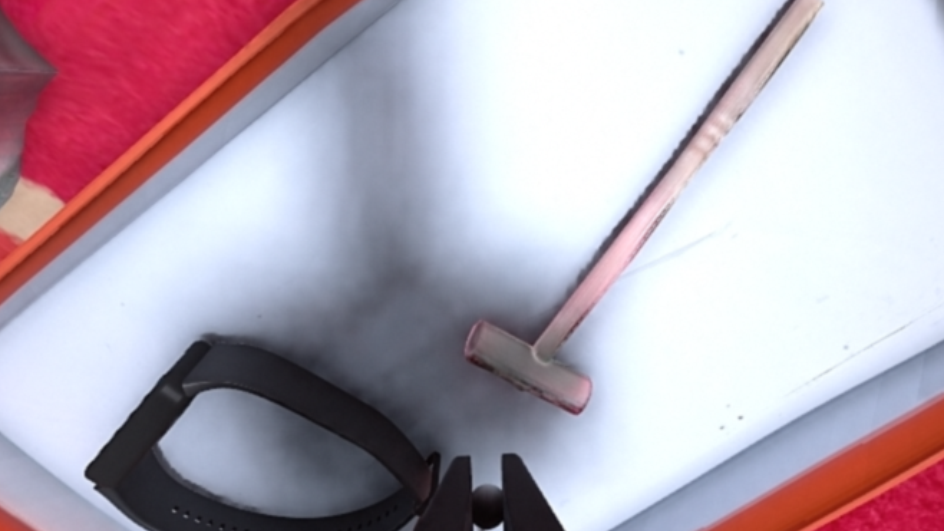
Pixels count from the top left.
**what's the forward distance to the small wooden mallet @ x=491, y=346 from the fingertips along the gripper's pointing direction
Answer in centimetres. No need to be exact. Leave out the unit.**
5

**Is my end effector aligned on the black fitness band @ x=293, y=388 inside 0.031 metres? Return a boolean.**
False

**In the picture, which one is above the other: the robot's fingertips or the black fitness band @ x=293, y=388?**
The black fitness band @ x=293, y=388

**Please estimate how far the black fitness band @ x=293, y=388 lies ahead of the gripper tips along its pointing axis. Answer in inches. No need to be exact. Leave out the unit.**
2

